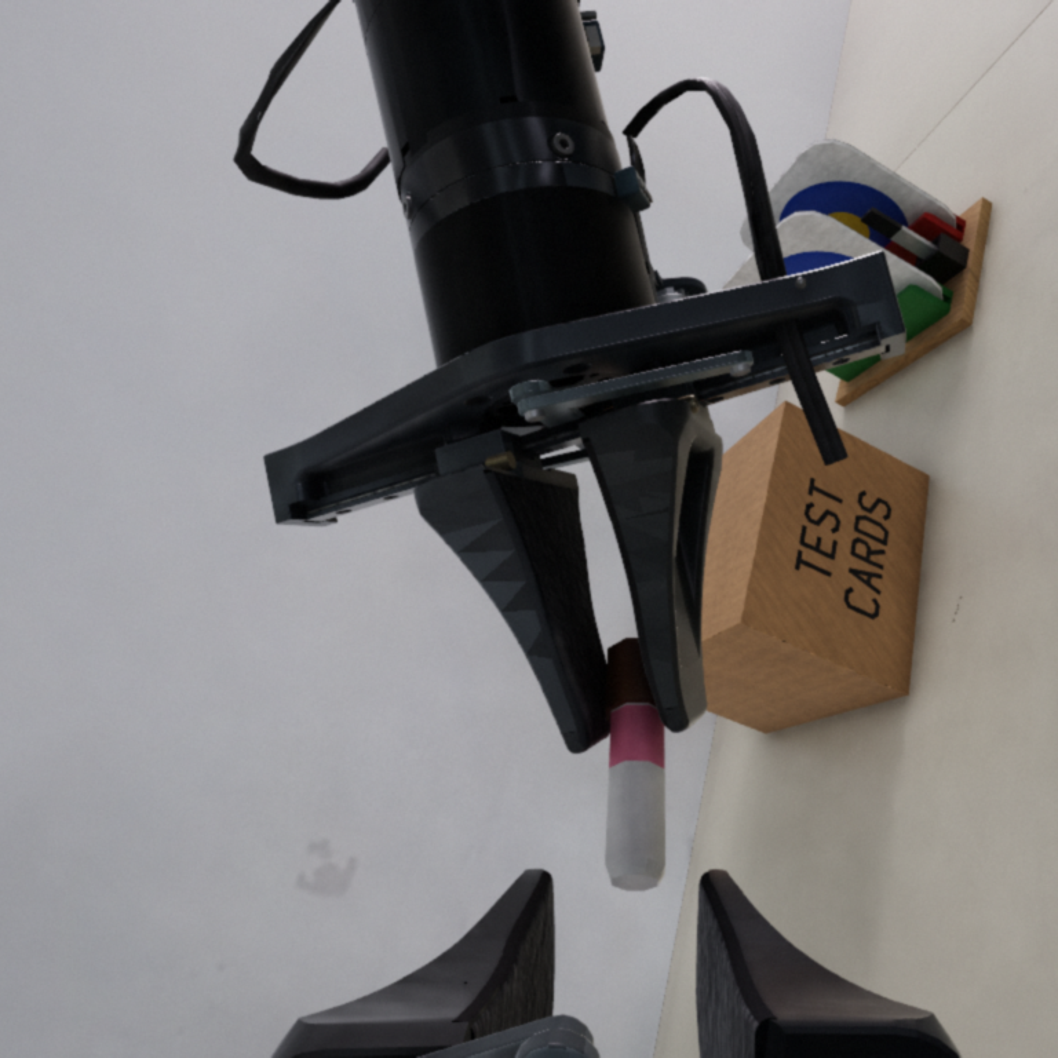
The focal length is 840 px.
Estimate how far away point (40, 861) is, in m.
0.432
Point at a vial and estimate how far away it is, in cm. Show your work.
Position in the image: (630, 832)
Endpoints: (609, 764), (665, 764)
Span in the image = 665 - 609 = 56 px
True span ≈ 1.3 cm
Depth = focal length × true span / span in the image = 840 × 1.3 / 56 = 19.5 cm
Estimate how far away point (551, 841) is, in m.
0.546
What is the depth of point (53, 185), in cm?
57.3
